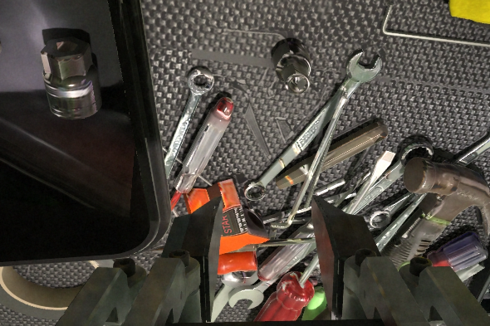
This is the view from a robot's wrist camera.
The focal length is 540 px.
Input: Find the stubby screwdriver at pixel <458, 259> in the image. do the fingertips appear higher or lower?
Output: higher
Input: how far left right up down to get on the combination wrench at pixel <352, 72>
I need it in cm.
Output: right: 5.7 cm and up: 2.5 cm
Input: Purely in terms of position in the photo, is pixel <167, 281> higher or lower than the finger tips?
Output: lower
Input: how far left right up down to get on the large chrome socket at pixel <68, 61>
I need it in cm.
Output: left: 10.5 cm and up: 3.8 cm
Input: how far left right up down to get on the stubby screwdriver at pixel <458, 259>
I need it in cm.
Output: right: 16.3 cm and down: 13.8 cm
